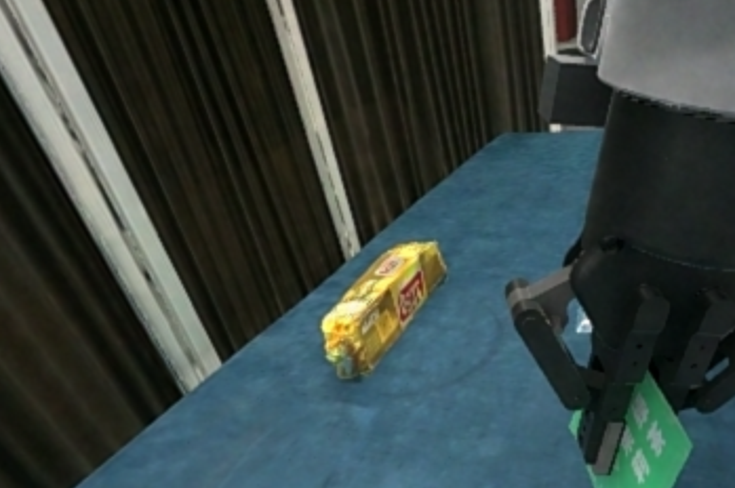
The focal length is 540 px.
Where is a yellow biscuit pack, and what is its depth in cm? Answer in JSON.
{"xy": [384, 299], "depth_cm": 51.0}
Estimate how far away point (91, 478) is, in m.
0.439
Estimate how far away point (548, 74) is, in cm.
24.0
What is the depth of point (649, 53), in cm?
15.4
